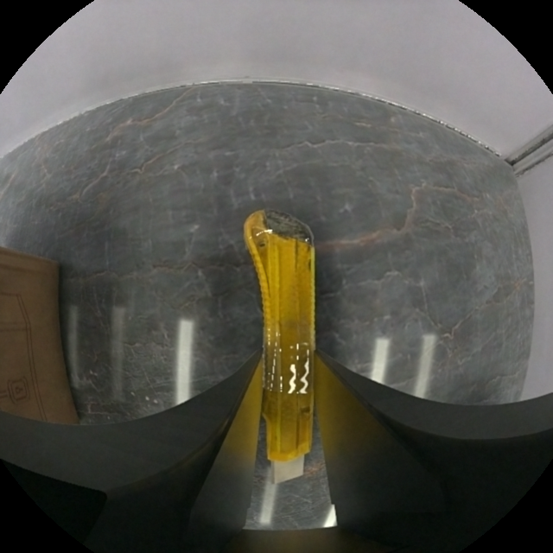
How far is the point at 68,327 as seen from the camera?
139mm

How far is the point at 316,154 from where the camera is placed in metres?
0.16

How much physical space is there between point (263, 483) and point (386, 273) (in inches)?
7.34

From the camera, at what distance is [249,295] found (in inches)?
5.67

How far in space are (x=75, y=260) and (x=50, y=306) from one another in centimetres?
4.8

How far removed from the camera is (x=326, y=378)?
0.241 feet

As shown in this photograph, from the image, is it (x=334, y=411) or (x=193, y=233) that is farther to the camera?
(x=193, y=233)

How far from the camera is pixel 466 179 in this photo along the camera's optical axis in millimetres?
158

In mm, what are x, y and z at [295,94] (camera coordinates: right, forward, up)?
(18, 166, 170)

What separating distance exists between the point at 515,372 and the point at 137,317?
372 mm

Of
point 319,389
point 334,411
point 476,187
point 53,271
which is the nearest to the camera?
point 334,411

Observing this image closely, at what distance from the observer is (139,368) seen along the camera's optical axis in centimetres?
13.7

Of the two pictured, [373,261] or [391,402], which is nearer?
[391,402]

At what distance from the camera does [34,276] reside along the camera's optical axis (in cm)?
11.2

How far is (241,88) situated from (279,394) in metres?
0.25

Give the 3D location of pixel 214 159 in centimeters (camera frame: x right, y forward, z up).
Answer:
(-4.8, 15.6, 9.0)

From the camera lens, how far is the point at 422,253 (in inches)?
5.83
